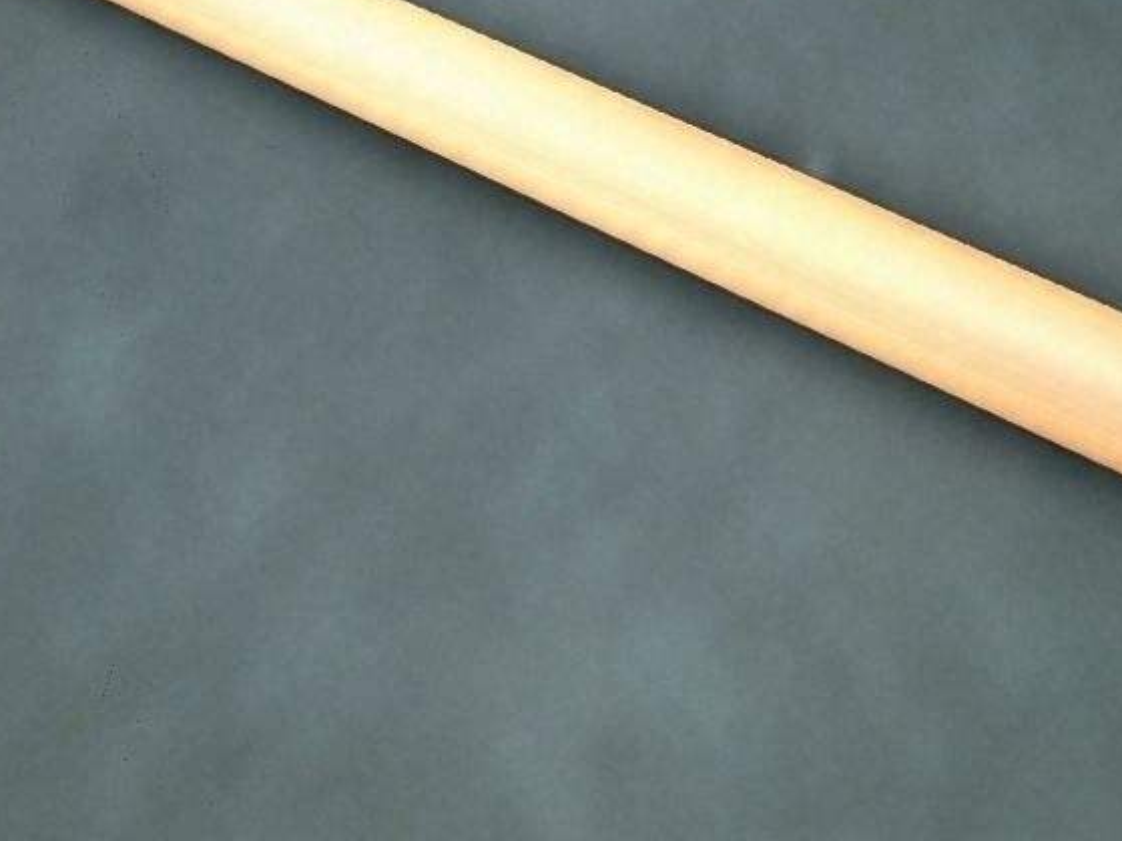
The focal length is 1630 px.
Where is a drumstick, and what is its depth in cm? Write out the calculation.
Position in the image: (763, 247)
Endpoints: (626, 240), (679, 120)
Size in pixels = √((679 - 626)² + (240 - 120)²) = 131 px
Physical size ≈ 1.5 cm
Distance = focal length × physical size / size in pixels = 1630 × 1.5 / 131 = 18.7 cm
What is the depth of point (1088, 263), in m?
0.180
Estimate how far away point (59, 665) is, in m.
0.196
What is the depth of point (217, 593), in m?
0.194
